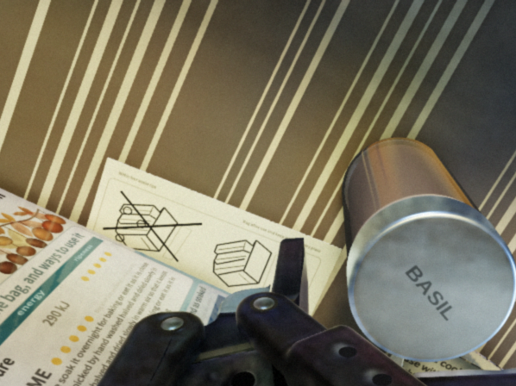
How far in front of the end effector tip, along its axis, is the surface at (230,41)? In inches, please.
Answer: 2.7 inches
Report the depth value at the surface at (214,120). In inches, please.
Answer: 9.0 inches
Should the TCP slide left or right to align with the surface at (230,41)?
Answer: Left
how far to the surface at (76,90) from the fingertips
In inches, please.
Answer: 5.9 inches
how far left right up down to get on the surface at (214,120)
In inches, please.
Answer: Left by 2.9 inches, up by 1.1 inches
